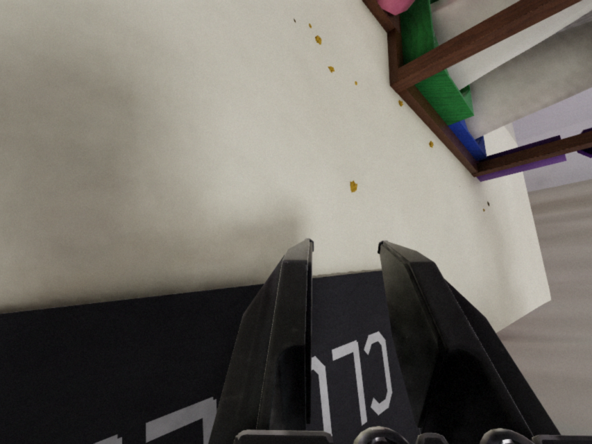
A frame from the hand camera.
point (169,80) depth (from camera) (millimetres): 111
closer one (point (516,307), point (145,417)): point (145,417)
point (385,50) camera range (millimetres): 258
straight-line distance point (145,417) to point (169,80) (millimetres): 106
